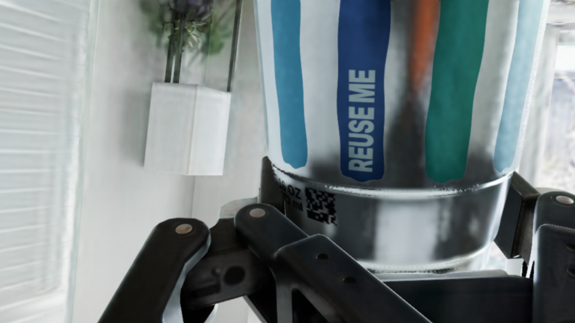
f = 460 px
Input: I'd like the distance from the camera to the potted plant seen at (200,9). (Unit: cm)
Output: 172.3 centimeters
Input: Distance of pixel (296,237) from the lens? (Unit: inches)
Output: 4.3 inches
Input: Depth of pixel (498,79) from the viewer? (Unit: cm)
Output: 10.4 centimeters
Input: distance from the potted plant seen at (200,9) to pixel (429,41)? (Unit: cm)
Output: 174.9 centimeters
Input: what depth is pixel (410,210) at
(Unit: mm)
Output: 113 millimeters
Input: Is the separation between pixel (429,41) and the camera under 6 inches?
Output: yes
